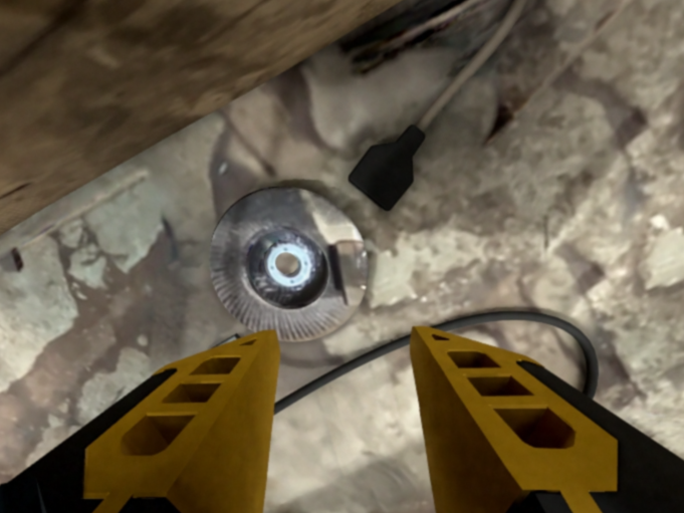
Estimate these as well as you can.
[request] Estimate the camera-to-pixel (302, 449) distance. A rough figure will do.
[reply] 21 cm
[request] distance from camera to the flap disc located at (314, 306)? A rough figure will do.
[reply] 17 cm
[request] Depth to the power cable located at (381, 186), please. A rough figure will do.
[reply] 16 cm
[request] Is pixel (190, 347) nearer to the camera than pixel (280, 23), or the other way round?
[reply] Pixel (280, 23)
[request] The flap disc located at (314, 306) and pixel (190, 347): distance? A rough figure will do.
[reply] 11 cm
